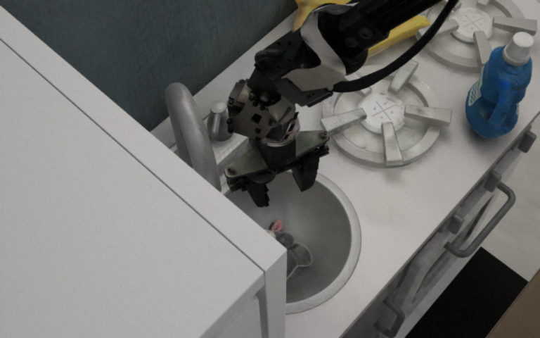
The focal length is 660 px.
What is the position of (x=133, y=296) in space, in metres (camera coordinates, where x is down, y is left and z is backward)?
(0.045, 0.048, -0.234)

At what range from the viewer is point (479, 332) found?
1.10 m

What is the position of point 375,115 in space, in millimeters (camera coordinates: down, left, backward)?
(-57, -113, -706)

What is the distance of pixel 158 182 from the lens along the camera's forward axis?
10.12 inches

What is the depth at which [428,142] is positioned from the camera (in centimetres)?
69.1

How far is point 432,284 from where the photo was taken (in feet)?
3.36

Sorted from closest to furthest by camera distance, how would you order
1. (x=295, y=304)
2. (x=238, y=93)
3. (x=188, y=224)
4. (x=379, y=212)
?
1. (x=188, y=224)
2. (x=238, y=93)
3. (x=295, y=304)
4. (x=379, y=212)

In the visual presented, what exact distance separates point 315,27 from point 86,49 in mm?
236

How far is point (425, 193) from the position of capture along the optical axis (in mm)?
672

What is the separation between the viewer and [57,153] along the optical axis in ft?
0.87

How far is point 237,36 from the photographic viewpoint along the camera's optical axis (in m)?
0.74

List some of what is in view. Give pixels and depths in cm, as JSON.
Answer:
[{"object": "spout", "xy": [188, 135], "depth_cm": 52.5}, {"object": "blue detergent bottle", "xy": [490, 115], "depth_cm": 67.0}]

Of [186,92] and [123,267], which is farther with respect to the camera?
[186,92]

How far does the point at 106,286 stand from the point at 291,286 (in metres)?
0.46

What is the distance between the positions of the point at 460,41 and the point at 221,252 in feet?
1.98

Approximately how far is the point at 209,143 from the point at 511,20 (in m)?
0.42

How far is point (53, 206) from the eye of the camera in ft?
0.83

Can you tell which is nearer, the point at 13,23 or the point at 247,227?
the point at 247,227
